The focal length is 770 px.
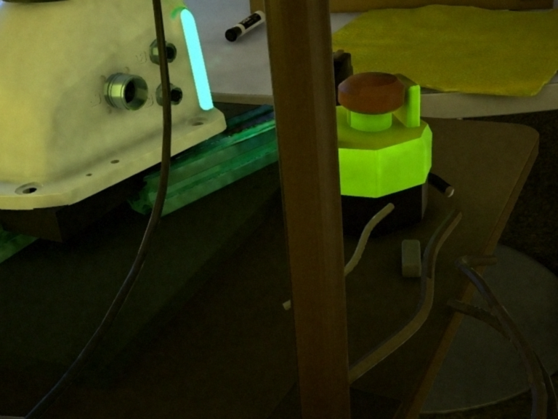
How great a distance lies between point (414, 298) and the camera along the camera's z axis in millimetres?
435

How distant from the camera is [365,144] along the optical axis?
47.8 cm

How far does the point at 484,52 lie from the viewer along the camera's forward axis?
91.1 cm

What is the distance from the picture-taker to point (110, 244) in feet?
1.63

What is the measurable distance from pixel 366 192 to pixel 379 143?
1.25 inches

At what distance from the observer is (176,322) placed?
433 mm

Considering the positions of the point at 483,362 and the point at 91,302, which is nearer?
the point at 91,302

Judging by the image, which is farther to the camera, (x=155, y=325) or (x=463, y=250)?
(x=463, y=250)

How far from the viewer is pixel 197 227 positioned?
50.8 centimetres

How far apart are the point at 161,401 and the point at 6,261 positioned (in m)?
0.17

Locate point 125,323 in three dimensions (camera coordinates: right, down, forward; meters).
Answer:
(-0.083, 0.061, 0.413)

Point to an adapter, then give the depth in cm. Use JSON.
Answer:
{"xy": [414, 267], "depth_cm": 45.0}

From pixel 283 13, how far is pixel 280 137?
0.151ft

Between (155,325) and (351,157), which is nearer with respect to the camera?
(155,325)

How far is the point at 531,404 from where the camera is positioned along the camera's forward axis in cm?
141.4

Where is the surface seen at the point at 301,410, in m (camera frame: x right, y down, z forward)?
(0.010, 0.088, 0.337)

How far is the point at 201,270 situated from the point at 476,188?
0.716ft

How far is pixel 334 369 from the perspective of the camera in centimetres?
32.1
